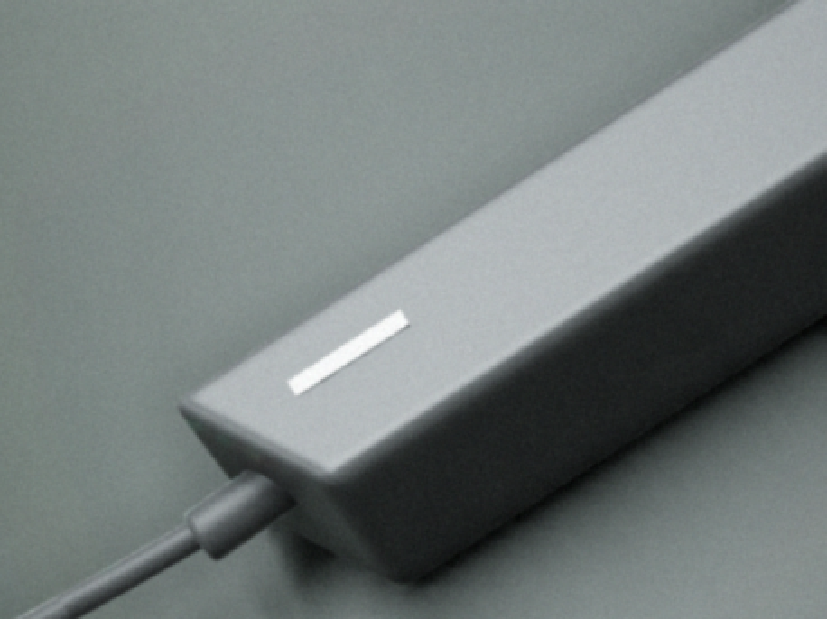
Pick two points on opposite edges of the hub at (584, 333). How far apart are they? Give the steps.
True size ≈ 3.2 cm
Edge pixels: (494, 193), (647, 429)
Apparent size = √((647 − 494)² + (429 − 193)²) = 281 px
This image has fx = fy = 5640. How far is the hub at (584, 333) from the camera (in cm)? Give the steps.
Distance from the camera = focal length × true size ÷ apparent size = 5640 × 3.2 ÷ 281 = 64.2 cm
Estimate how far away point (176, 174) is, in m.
0.651
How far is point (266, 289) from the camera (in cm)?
63.9
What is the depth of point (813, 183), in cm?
59.0
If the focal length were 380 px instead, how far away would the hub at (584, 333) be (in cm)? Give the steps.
Distance from the camera = focal length × true size ÷ apparent size = 380 × 3.2 ÷ 281 = 4.3 cm
